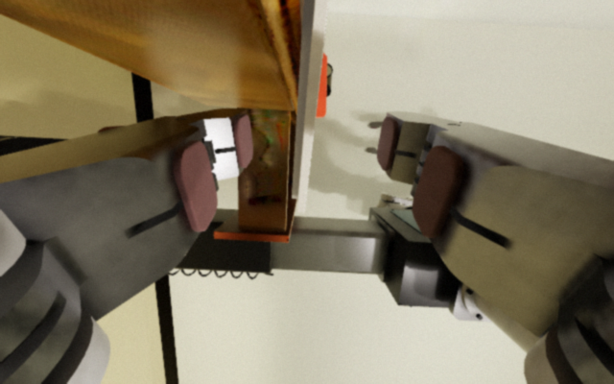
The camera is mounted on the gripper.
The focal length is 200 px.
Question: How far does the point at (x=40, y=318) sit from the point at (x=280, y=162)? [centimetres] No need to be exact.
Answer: Approximately 38 centimetres.

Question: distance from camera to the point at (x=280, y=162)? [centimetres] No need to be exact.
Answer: Approximately 40 centimetres.

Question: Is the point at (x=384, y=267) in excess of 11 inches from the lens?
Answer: Yep.

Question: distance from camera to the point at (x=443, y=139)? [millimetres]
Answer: Approximately 68 millimetres.

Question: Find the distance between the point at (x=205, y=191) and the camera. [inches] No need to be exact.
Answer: Approximately 3 inches.

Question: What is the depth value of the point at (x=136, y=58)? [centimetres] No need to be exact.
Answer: Approximately 17 centimetres.

